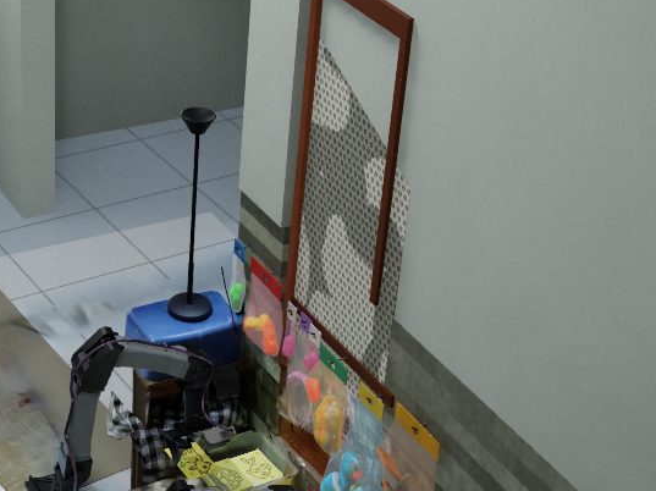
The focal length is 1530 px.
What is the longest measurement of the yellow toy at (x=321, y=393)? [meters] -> Probably 0.24m.
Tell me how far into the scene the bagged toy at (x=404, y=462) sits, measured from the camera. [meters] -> It's about 3.16m away.
